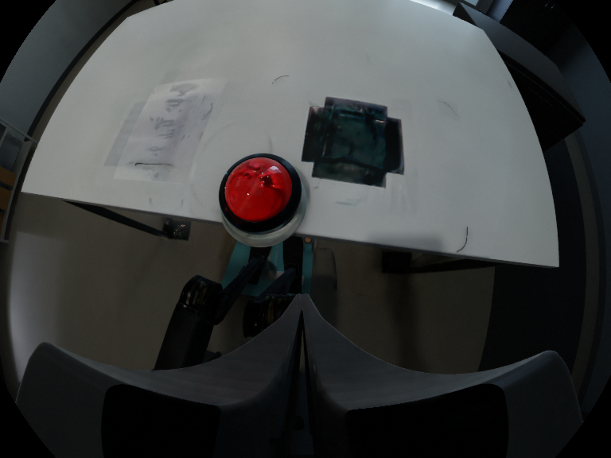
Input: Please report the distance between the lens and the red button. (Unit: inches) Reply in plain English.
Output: The distance from the camera to the red button comes out to 9.5 inches.
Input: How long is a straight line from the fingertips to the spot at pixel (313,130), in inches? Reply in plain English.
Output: Measured from the fingertips, the spot at pixel (313,130) is 10.9 inches away.
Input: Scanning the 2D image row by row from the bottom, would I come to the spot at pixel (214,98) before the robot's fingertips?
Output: No.
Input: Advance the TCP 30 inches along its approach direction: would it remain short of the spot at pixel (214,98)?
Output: No
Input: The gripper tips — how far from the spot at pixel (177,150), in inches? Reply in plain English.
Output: Right now, the spot at pixel (177,150) is 13.0 inches from the gripper tips.
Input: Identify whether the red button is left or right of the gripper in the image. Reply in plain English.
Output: From the hand's current position, the red button is to the left.
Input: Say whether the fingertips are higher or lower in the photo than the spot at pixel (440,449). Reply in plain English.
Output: In the photo, the fingertips appear higher than the spot at pixel (440,449).
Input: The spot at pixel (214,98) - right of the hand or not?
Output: No
